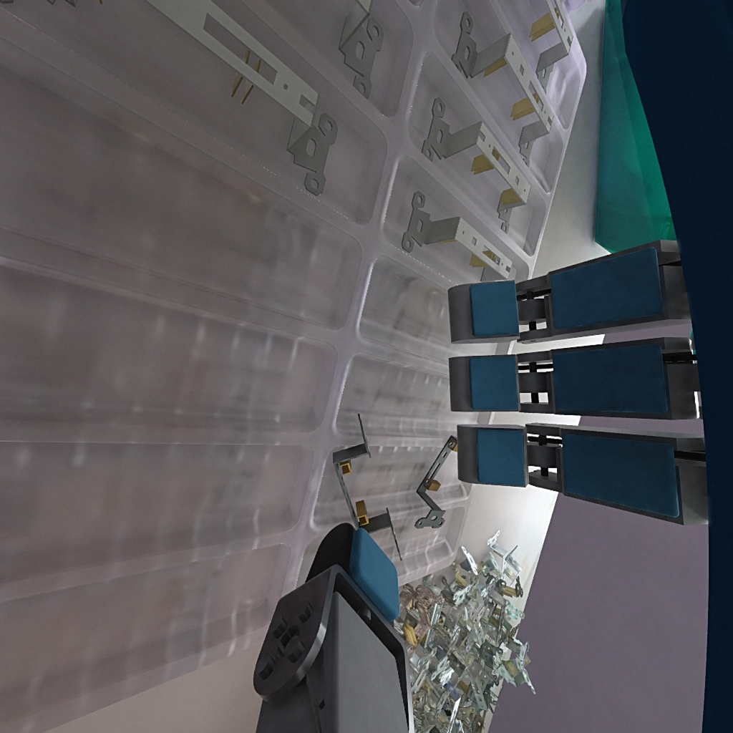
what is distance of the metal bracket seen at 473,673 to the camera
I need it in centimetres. 41.7 centimetres
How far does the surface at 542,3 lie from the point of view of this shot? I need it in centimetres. 20.2 centimetres
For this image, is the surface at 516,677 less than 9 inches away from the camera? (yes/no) no
